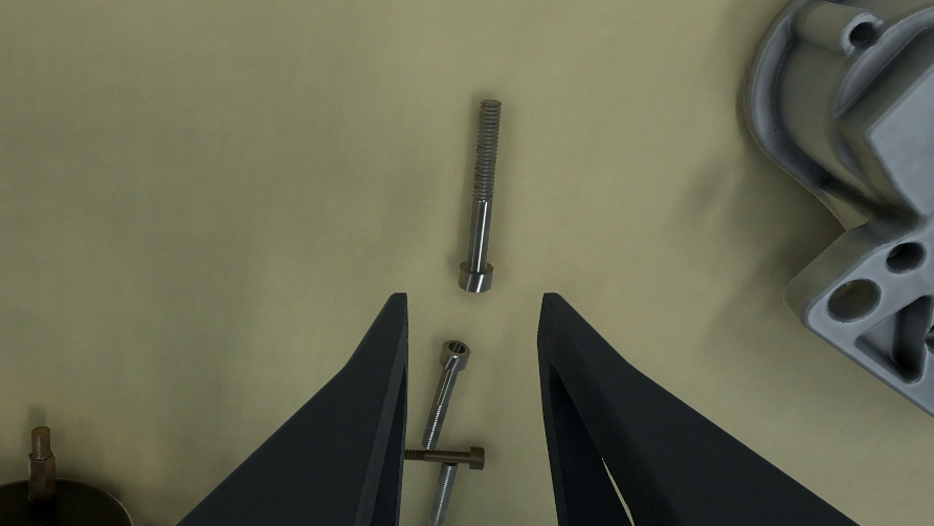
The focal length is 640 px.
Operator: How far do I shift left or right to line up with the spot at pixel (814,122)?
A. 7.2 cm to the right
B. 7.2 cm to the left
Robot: A
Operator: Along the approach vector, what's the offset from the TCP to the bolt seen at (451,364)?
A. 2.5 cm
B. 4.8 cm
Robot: A
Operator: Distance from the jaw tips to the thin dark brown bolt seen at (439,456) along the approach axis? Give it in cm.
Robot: 2.1 cm
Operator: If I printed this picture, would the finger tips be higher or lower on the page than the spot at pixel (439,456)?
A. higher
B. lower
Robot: A
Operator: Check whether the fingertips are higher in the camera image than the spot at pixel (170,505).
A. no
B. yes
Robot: B
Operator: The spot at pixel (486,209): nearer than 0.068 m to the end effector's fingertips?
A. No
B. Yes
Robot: B
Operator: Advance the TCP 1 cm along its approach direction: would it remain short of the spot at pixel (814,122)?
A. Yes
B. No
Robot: A
